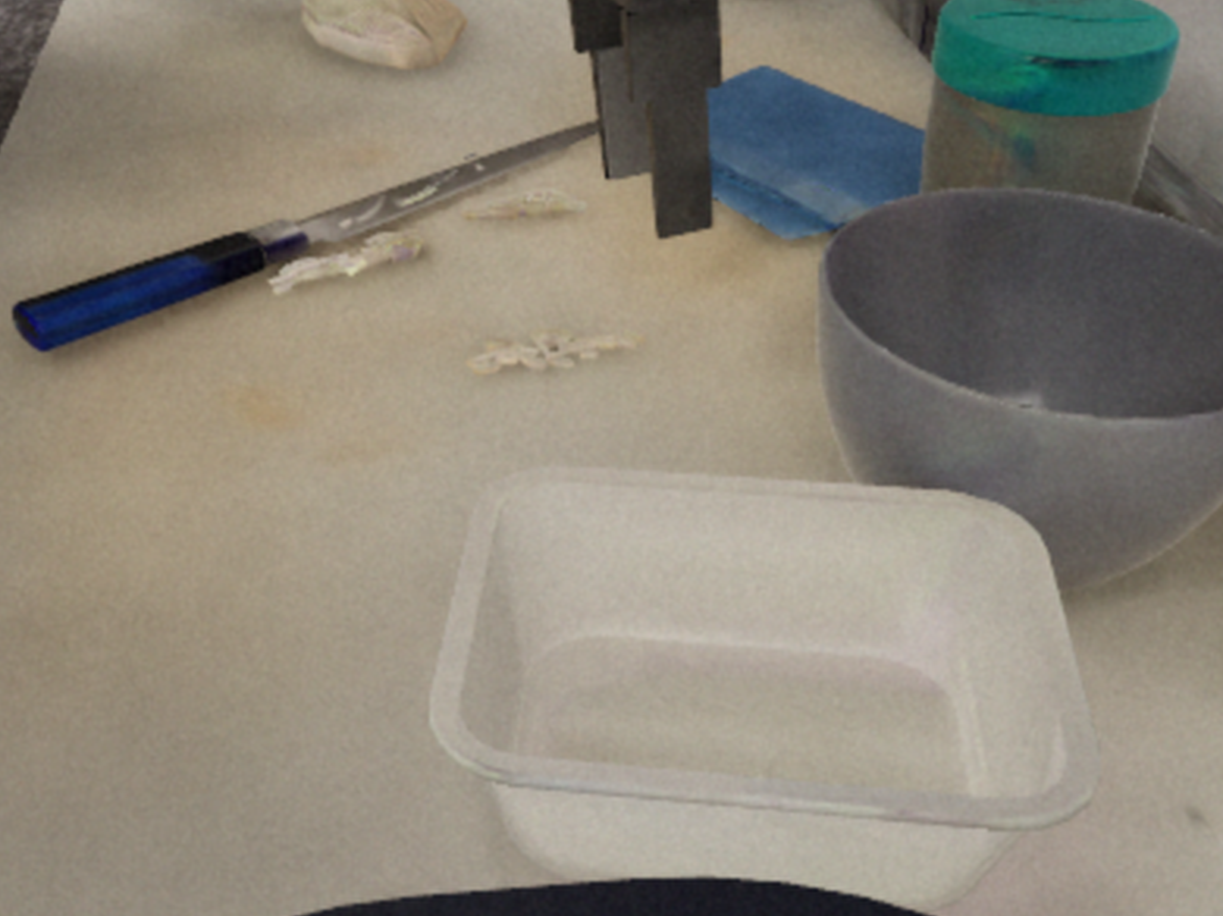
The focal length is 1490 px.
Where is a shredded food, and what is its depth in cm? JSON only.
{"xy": [493, 349], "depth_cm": 58.2}
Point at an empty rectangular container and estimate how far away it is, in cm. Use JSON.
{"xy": [600, 748], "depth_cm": 41.7}
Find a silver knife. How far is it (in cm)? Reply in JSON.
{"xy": [51, 321], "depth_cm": 58.5}
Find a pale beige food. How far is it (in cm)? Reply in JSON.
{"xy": [409, 29], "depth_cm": 82.2}
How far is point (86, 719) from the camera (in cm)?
43.0
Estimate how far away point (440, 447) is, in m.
0.538
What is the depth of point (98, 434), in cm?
54.8
